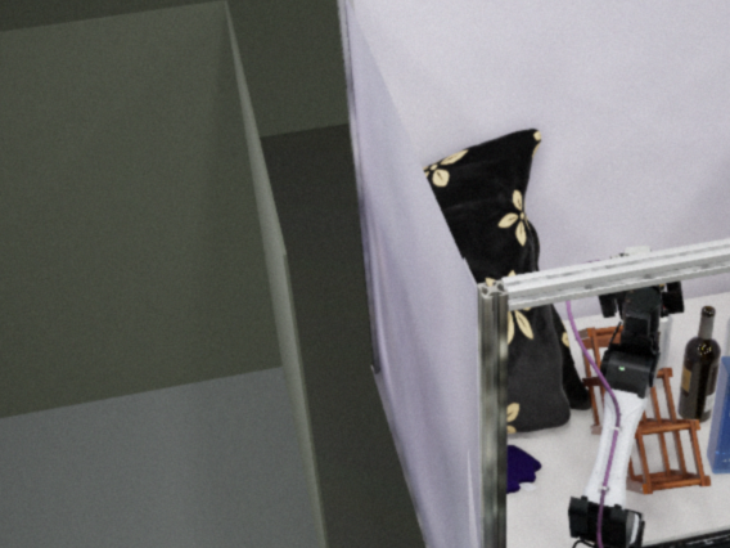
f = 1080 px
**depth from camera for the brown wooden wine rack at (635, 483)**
6.7 feet

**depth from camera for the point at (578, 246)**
8.5 feet

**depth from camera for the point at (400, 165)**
5.7 feet

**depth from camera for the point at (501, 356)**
4.3 feet

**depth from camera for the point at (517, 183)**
7.7 feet

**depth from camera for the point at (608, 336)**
7.8 feet

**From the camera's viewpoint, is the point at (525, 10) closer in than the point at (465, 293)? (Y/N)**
N

